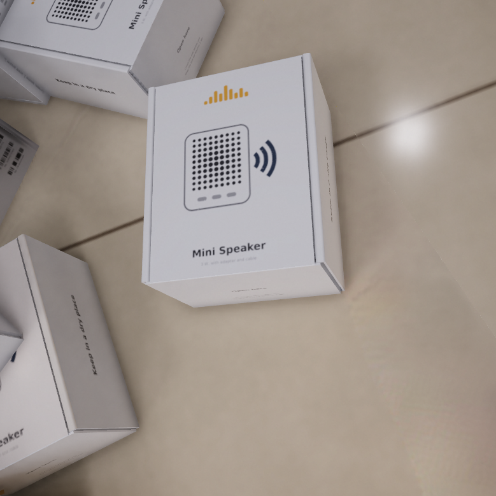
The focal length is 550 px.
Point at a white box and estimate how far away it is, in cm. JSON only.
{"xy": [270, 226], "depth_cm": 36.3}
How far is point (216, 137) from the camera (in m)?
0.396
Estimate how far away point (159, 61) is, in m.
0.468
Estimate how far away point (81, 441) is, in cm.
39.3
